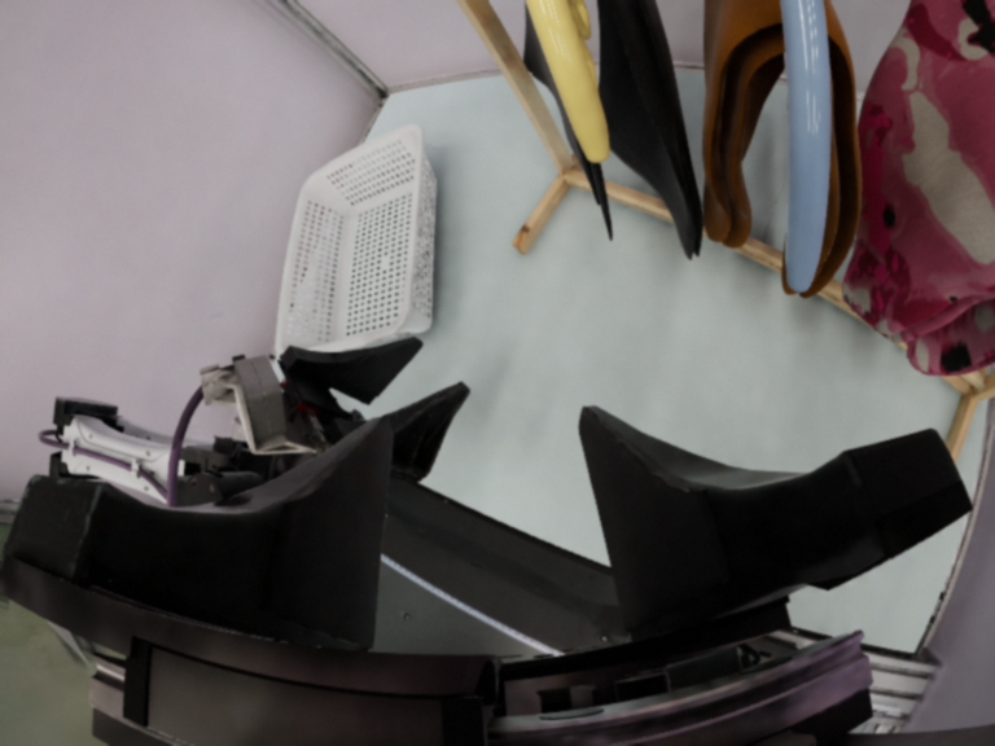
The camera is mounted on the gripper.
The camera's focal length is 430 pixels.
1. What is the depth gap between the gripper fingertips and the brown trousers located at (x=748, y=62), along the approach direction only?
6.2 centimetres
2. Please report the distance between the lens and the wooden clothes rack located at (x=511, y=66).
35.7 centimetres
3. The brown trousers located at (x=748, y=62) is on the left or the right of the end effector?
right
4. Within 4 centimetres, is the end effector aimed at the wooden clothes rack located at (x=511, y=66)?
no
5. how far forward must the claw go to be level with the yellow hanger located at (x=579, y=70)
5.3 centimetres
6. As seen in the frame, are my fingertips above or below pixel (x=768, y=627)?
above
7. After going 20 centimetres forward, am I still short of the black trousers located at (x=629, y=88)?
yes
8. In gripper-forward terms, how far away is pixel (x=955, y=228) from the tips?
3.3 centimetres
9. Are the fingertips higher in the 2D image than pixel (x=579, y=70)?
no
